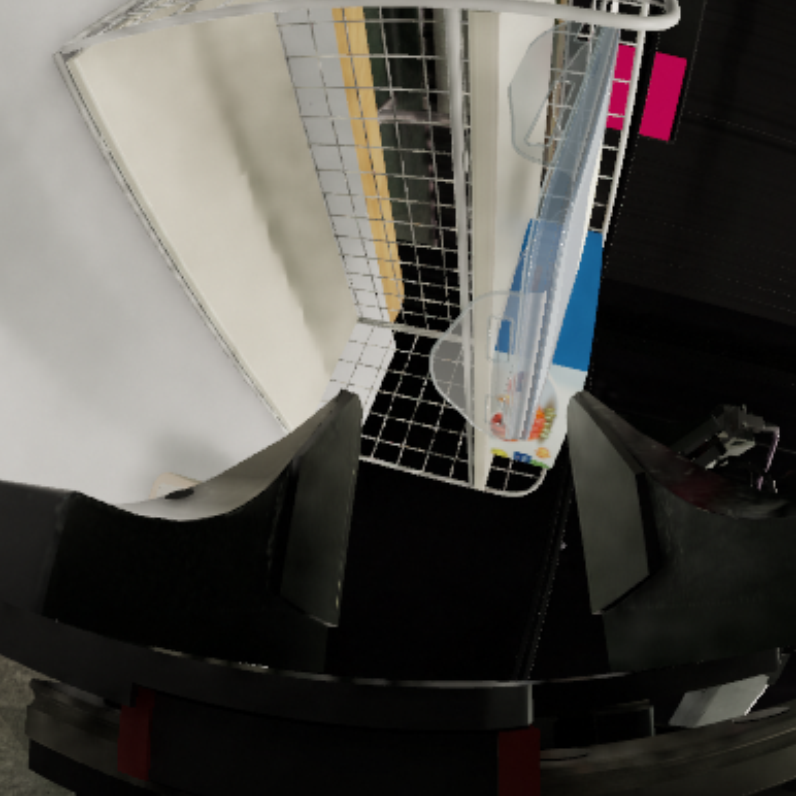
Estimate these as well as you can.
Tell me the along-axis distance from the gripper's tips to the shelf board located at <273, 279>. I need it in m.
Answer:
0.183 m in the pointing direction.
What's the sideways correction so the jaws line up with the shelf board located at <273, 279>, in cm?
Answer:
Around 13.8 cm left.
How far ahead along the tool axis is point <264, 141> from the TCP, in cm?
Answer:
22.0 cm forward.
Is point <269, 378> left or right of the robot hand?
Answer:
Left!
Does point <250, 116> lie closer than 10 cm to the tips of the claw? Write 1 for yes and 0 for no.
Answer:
0
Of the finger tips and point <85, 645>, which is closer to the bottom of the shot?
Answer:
Point <85, 645> is nearer the bottom of the shot than the finger tips.
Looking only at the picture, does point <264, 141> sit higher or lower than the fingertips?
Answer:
In the picture, point <264, 141> appears higher than the fingertips.
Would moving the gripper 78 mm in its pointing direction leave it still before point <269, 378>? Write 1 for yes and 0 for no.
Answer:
1
